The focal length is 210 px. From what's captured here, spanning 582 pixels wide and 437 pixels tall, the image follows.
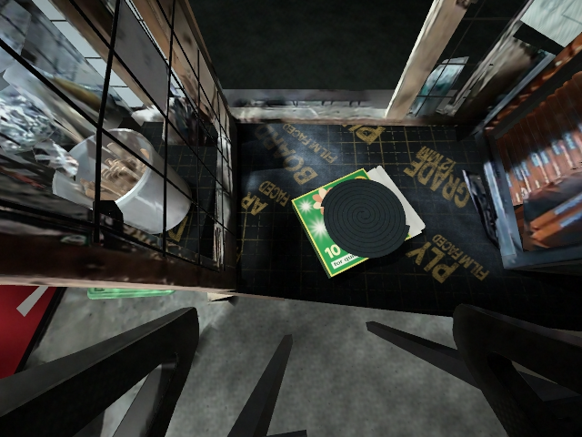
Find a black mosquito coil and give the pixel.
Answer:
(353, 208)

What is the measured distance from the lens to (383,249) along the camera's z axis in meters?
0.308

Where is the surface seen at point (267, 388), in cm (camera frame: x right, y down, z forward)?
(-5.3, 38.5, 48.5)

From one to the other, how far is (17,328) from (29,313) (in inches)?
3.02

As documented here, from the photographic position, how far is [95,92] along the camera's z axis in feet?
1.217

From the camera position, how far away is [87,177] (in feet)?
1.068

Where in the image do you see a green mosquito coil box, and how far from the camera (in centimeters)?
[340,261], 31.0 centimeters

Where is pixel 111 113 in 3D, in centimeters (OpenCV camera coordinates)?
(-34.7, -20.3, 41.3)

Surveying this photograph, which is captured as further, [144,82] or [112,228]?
[144,82]

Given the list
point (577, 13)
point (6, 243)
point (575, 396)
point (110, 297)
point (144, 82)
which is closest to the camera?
point (6, 243)

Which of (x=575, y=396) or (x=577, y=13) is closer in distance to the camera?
(x=577, y=13)

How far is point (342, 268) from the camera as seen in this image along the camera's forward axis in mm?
306

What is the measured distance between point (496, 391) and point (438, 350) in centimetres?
65.2

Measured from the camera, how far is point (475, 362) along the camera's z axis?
0.068 m

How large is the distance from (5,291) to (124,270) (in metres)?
1.762

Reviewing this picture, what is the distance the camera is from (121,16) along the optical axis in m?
0.143

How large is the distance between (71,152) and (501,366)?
46.0cm

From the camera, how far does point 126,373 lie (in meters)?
0.044

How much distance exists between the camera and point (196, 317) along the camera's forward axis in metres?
0.076
